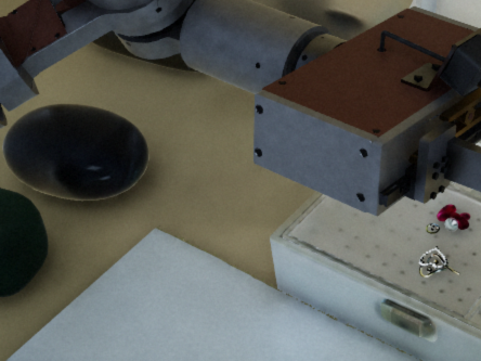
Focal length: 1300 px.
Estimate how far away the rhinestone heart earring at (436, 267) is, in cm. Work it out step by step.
Actual size ≈ 1.9 cm
Edges: (425, 277), (447, 259)
Apparent size = √((447 − 425)² + (277 − 259)²) = 28 px
Distance from the camera = focal length × actual size / apparent size = 1300 × 1.9 / 28 = 88.2 cm
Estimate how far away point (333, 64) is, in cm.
72.2
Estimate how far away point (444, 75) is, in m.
0.692
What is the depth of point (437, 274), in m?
0.856
